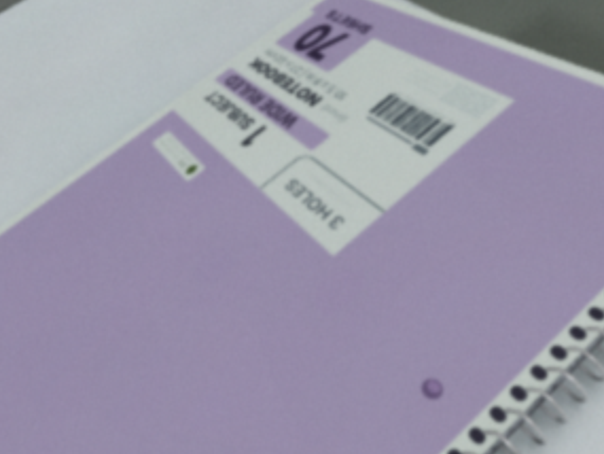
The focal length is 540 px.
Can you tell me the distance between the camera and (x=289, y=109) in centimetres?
24.4

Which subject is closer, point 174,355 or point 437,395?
point 437,395

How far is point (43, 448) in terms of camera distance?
182 millimetres

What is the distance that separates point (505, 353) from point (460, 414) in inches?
0.84

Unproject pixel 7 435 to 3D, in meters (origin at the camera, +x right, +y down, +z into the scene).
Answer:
(-0.102, 0.070, 0.187)

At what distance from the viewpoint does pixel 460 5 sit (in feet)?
4.658

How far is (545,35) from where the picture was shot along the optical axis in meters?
1.280

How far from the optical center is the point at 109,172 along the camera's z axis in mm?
251

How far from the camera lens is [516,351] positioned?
165 mm

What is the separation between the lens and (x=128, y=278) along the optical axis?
212 millimetres

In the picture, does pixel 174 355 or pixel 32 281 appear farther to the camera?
pixel 32 281

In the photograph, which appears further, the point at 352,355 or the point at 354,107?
the point at 354,107

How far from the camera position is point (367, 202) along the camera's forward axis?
0.204 metres

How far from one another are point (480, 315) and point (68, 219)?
0.574 feet

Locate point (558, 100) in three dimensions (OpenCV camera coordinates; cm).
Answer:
(9.3, -4.9, 20.9)

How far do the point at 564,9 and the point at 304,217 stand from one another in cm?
136.7

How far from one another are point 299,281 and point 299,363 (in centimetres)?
2.8

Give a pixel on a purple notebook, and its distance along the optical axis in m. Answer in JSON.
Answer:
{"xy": [405, 317], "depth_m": 0.177}
